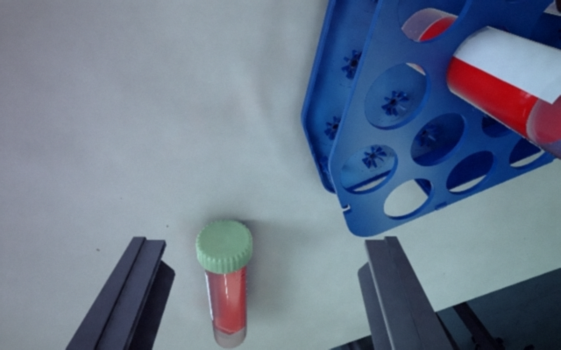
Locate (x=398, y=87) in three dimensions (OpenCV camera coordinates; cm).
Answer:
(6.5, -4.9, 18.0)

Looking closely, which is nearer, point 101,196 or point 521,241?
point 101,196

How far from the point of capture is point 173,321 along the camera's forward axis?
0.268 m

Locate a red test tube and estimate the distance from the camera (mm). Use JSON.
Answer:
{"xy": [229, 317], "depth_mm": 231}

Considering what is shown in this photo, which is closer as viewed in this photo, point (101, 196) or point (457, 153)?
point (457, 153)

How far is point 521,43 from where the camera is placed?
0.110 meters

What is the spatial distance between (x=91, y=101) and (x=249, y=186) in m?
0.095

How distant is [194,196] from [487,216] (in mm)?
248

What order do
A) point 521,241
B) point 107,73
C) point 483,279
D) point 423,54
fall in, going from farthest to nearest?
point 483,279 > point 521,241 > point 107,73 > point 423,54

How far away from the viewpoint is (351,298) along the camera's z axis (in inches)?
12.30

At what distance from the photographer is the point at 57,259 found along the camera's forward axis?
0.201m

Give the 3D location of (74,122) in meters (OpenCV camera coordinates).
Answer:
(-0.098, -0.025, 0.154)

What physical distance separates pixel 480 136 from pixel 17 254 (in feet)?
0.860

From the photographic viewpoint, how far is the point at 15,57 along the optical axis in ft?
0.438

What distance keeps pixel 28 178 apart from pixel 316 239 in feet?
0.595

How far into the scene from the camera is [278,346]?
336mm

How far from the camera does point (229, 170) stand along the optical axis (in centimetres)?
19.1

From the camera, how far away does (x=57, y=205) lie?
17.9 cm
